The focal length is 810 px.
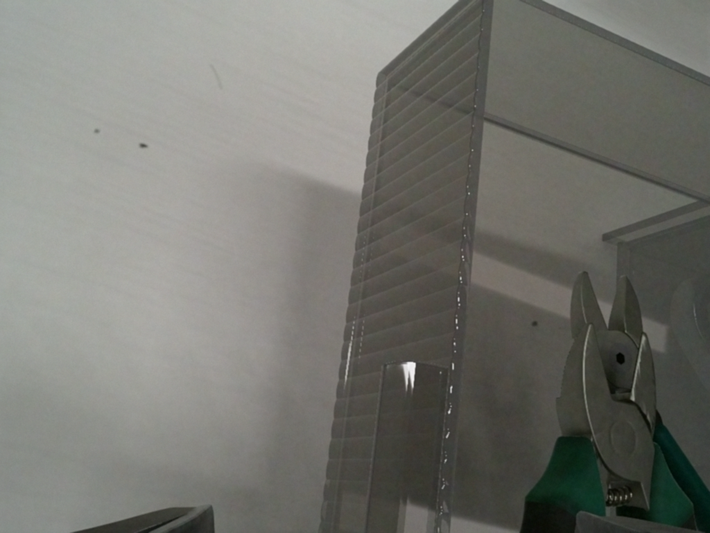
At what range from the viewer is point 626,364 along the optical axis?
0.723 feet

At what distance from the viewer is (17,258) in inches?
8.74

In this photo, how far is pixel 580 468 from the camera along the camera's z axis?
0.617 feet

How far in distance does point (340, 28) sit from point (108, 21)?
8.1 cm

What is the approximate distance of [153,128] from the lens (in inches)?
9.75

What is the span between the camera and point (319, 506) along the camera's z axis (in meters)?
0.245

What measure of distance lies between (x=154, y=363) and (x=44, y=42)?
0.100 metres

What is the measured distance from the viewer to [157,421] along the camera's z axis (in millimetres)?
229

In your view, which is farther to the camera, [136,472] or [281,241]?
[281,241]

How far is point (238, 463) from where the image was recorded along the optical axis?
9.34 inches

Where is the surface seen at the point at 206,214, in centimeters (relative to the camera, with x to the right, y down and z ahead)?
(-4.6, -1.6, 24.9)

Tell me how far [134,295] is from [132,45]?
79 mm

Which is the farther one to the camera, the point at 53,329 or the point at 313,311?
the point at 313,311

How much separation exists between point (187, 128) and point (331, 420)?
102 millimetres

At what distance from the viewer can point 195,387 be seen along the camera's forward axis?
23.6 cm

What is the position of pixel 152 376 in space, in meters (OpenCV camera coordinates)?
(-0.058, 0.032, 0.232)

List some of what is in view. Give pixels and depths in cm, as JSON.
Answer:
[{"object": "green handled cutting pliers", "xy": [594, 414], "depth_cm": 19.4}]
